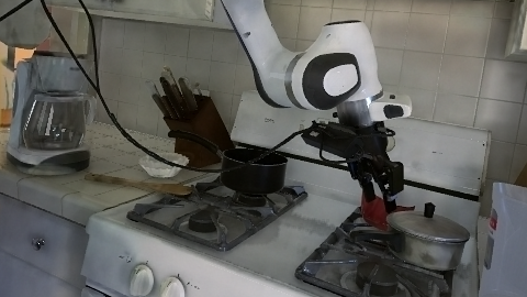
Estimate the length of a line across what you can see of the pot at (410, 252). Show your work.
Actual size ~ 22.4 cm
Edges: (350, 233), (462, 255)
Size in the image = sqrt((462 - 350)**2 + (255 - 233)**2) = 114 px
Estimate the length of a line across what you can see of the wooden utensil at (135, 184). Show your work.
Actual size ~ 28.1 cm
Edges: (84, 178), (191, 191)
Size in the image = sqrt((191 - 84)**2 + (191 - 178)**2) = 108 px
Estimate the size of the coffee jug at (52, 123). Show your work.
Actual size ~ 16.8 cm
Edges: (26, 123), (90, 123)
Size in the image = 90 - 26 = 64 px
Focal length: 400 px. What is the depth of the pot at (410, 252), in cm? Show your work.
Distance = focal length * actual size / size in the image = 400 * 22.4 / 114 = 78.6 cm
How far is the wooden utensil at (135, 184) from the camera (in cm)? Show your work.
Distance = focal length * actual size / size in the image = 400 * 28.1 / 108 = 104.1 cm
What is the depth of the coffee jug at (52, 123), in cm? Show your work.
Distance = focal length * actual size / size in the image = 400 * 16.8 / 64 = 105.0 cm
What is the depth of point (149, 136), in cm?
160.1
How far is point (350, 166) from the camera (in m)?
0.795
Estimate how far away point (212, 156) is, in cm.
131.9
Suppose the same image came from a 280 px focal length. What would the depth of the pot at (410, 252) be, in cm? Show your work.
Distance = focal length * actual size / size in the image = 280 * 22.4 / 114 = 55.0 cm
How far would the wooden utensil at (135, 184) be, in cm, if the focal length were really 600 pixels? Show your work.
Distance = focal length * actual size / size in the image = 600 * 28.1 / 108 = 156.1 cm
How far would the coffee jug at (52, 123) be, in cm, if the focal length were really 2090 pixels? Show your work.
Distance = focal length * actual size / size in the image = 2090 * 16.8 / 64 = 548.6 cm
